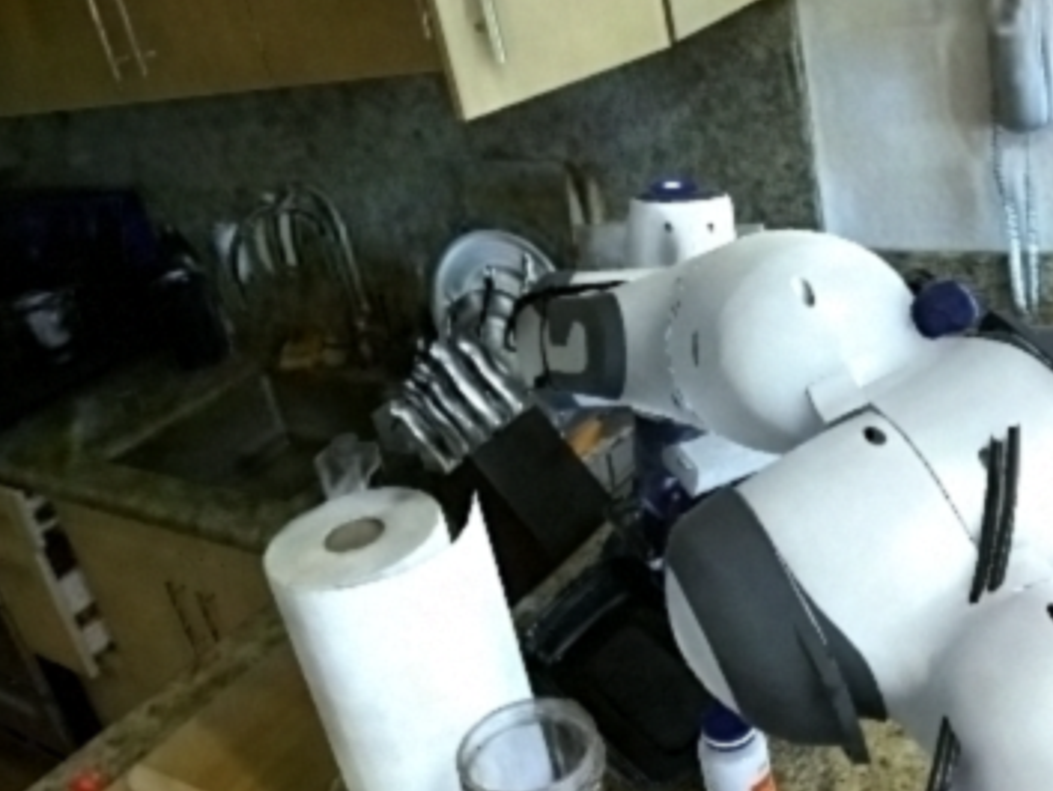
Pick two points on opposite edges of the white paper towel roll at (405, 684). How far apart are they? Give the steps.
True size ~ 16.0 cm
Edges: (317, 710), (518, 652)
Size in pixels = sqrt((518 - 317)**2 + (710 - 652)**2) = 209 px
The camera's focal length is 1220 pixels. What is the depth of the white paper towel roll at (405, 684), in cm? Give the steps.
Depth = focal length * true size / size in pixels = 1220 * 16.0 / 209 = 93.4 cm
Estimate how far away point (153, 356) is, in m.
2.679
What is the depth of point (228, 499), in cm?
194.1
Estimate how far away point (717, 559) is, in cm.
46.0
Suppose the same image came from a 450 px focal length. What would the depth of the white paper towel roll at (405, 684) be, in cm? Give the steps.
Depth = focal length * true size / size in pixels = 450 * 16.0 / 209 = 34.4 cm
